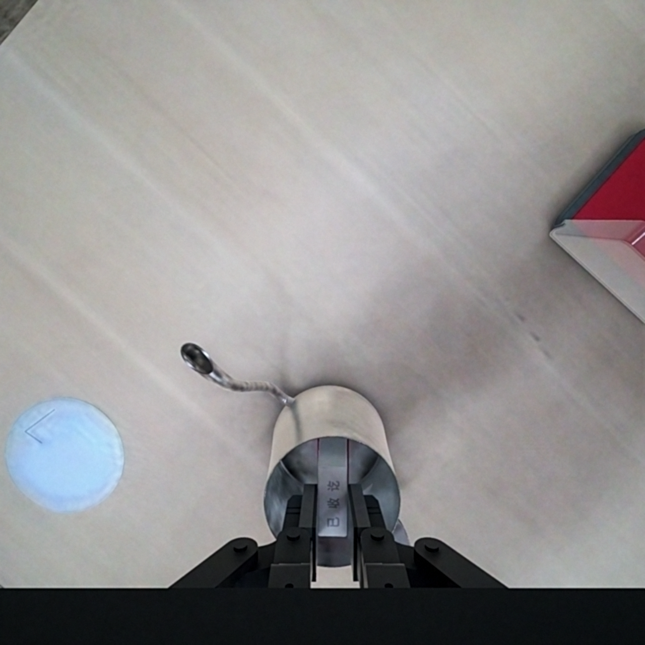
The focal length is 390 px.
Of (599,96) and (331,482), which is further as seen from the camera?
(599,96)

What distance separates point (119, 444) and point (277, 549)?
17.0 cm

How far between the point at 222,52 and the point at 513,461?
32.1cm

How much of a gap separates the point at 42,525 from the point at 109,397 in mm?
100

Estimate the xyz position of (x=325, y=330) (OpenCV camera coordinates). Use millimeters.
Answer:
(2, 5, 253)

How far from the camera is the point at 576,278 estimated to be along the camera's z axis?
251 mm

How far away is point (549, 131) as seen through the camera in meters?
0.244

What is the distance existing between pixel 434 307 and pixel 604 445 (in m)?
0.147

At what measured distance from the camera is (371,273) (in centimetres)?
25.0

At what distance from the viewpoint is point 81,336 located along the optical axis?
253 millimetres

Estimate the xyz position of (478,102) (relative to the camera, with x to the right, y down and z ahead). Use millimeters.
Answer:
(97, -137, 243)

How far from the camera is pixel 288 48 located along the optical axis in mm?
240

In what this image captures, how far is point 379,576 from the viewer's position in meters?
0.115

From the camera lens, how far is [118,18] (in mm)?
238

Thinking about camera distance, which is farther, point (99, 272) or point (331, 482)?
point (99, 272)

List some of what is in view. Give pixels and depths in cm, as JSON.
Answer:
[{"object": "pale blue round disc", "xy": [61, 468], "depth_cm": 25.7}]

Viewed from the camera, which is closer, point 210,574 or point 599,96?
point 210,574

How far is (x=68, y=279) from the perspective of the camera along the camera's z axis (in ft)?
0.821
